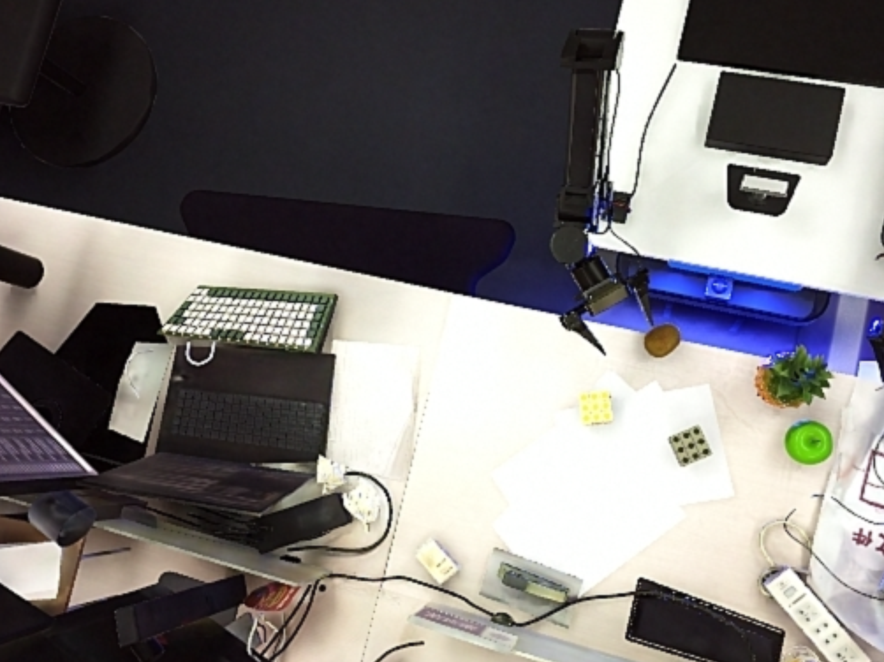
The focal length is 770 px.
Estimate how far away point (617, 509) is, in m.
1.418
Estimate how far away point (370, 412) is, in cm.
153.4
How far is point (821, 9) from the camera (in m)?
1.478
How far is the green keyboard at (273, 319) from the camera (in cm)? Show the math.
True size ≈ 34.4 cm
Opposite edges: (172, 313), (330, 323)
Size in pixels = sqrt((330 - 172)^2 + (323 - 313)^2) = 158 px
Depth = focal length * true size / size in pixels = 770 * 34.4 / 158 = 167.6 cm
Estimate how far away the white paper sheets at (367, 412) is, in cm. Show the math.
True size ≈ 25.8 cm
Opposite edges: (360, 471), (376, 343)
Size in pixels = sqrt((376 - 360)^2 + (471 - 343)^2) = 129 px
Depth = focal length * true size / size in pixels = 770 * 25.8 / 129 = 154.0 cm
